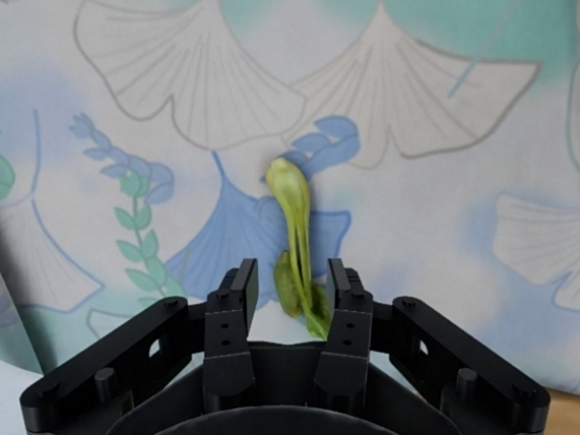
Can you see whether the point at (x=471, y=430) or the green pakchoi at (x=288, y=180) is farther from the camera? The green pakchoi at (x=288, y=180).
Can you see whether the point at (x=562, y=234) or the point at (x=8, y=211) is farther from the camera? The point at (x=8, y=211).
Can you see whether the point at (x=150, y=260) or the point at (x=419, y=131) is farther from the camera? The point at (x=150, y=260).
Can you tell how far the point at (x=570, y=311) is from the camera (cm)? No need to be exact. Don't use digits. Twenty-three centimetres.
the depth at the point at (x=200, y=92) (cm)? No need to be exact. Don't use digits. Twenty-two centimetres.
